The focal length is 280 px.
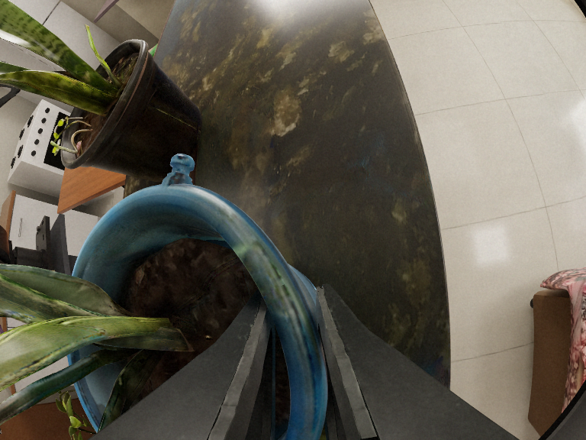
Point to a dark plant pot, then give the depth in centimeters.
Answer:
(104, 130), 17.0 centimeters

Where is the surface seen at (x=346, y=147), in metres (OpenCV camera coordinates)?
(0.041, -0.056, 0.211)

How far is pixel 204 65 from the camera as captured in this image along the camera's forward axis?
1.011 ft

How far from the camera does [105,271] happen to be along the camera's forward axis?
120 mm

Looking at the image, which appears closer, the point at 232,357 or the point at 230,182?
the point at 232,357

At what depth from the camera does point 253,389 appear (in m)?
0.050

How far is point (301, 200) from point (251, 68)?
0.551ft

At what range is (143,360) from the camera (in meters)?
0.085

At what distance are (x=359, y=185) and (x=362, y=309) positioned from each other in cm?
8.9

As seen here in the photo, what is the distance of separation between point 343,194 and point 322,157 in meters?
0.036

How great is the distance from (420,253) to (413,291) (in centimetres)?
2.5

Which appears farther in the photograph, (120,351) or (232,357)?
(120,351)

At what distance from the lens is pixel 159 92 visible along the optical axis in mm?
207

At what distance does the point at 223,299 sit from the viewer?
117 millimetres

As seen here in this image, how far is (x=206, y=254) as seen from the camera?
123 millimetres

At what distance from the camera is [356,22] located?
0.762 ft

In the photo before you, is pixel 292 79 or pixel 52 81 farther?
pixel 292 79

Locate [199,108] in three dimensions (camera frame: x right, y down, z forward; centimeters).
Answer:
(-10.7, -12.8, 29.0)

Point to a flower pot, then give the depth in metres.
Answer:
(75, 423), 0.121 metres
